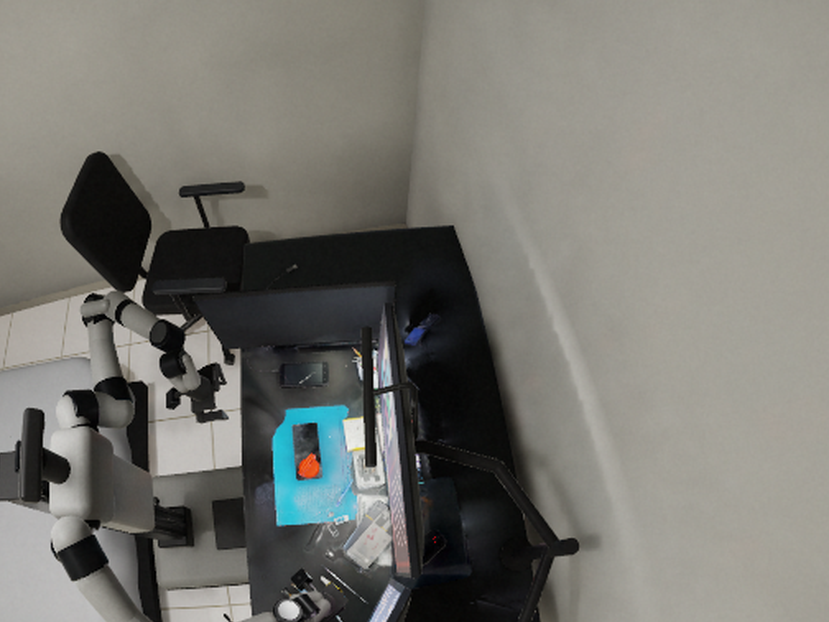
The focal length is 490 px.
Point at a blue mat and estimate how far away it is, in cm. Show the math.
Position in the image: (308, 496)
Opposite edges: (309, 408), (318, 523)
Size in pixels = sqrt((318 - 309)**2 + (523 - 408)**2) = 115 px
True size ~ 33.3 cm
Distance = focal length * true size / size in pixels = 490 * 33.3 / 115 = 141.9 cm
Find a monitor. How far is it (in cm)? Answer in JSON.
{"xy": [392, 621], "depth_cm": 80.9}
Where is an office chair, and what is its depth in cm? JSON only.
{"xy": [189, 255], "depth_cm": 200.2}
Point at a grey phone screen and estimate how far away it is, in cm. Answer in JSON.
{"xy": [361, 550], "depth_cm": 123.1}
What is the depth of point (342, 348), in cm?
148.5
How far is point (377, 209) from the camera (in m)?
2.439
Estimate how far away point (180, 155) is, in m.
1.821
